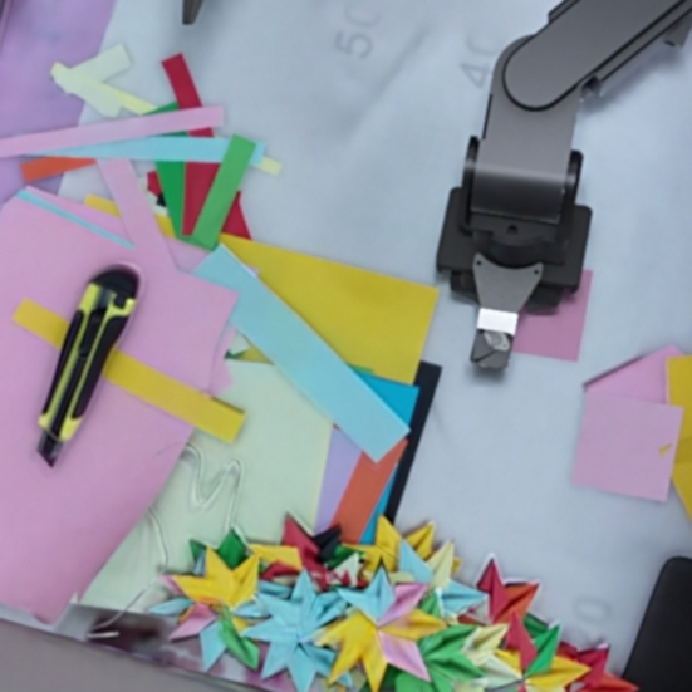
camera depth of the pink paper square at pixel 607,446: 1.21 meters
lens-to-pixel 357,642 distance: 1.15 meters
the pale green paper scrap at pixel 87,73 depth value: 1.29 meters
